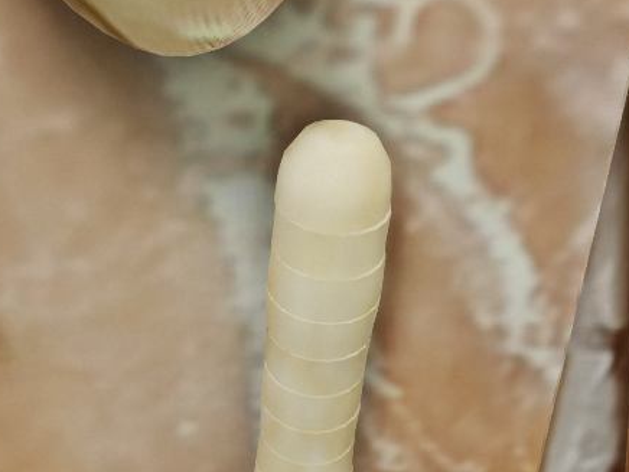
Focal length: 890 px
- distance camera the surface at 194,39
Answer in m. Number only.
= 0.153
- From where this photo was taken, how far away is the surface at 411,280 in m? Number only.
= 0.219
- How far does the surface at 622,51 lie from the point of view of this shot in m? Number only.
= 0.194
